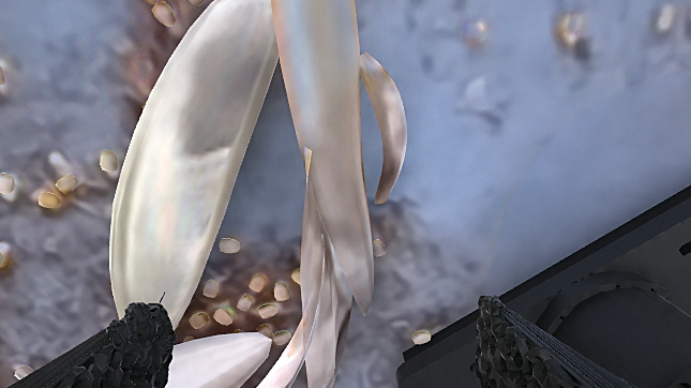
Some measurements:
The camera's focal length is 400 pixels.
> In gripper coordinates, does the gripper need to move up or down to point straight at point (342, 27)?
up
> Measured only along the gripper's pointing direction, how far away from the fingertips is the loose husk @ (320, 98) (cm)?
6.2 cm
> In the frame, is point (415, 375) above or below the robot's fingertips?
below
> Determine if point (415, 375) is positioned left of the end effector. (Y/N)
N
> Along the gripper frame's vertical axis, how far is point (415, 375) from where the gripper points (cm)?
down: 9.8 cm
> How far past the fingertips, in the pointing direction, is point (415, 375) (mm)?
61 mm
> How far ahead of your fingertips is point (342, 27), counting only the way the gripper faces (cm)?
5.8 cm
